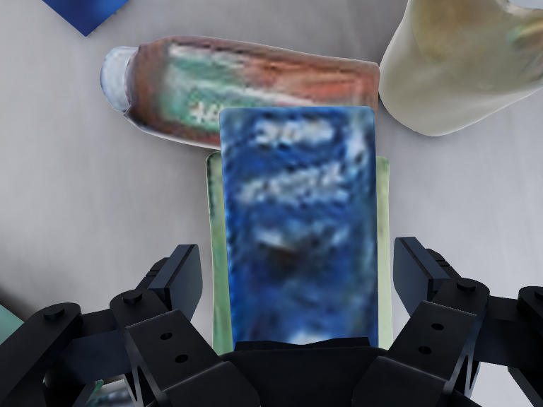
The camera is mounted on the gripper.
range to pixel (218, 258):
182 millimeters
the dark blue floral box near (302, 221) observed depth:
124 millimeters
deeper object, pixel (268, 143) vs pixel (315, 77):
pixel (315, 77)
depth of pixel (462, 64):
159 millimeters
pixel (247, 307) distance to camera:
125 millimeters
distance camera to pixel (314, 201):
124 millimeters
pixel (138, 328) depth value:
87 millimeters
